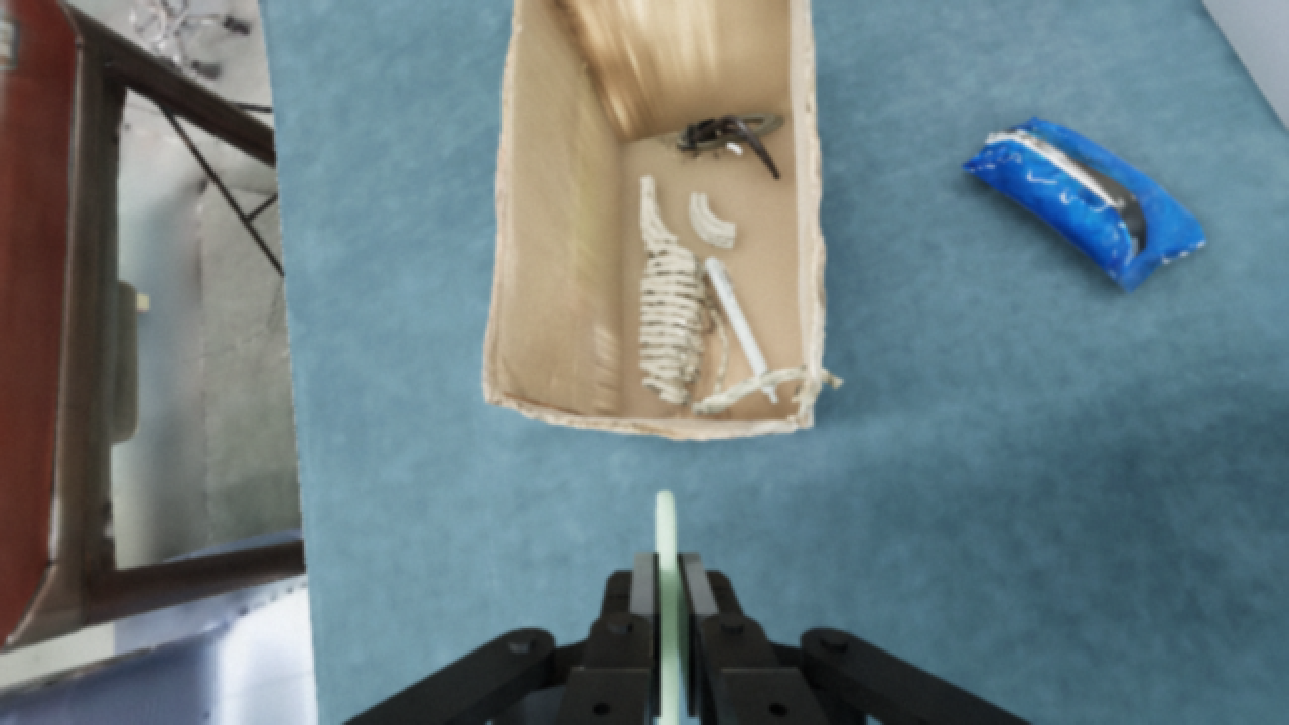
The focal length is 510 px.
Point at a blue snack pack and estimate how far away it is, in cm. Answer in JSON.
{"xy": [1134, 234], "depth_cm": 26.7}
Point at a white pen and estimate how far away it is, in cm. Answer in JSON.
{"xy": [738, 323], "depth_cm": 33.5}
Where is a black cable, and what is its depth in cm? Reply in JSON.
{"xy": [711, 129], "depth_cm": 34.6}
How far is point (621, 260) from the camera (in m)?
0.37
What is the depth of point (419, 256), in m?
0.44
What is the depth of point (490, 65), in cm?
45.4
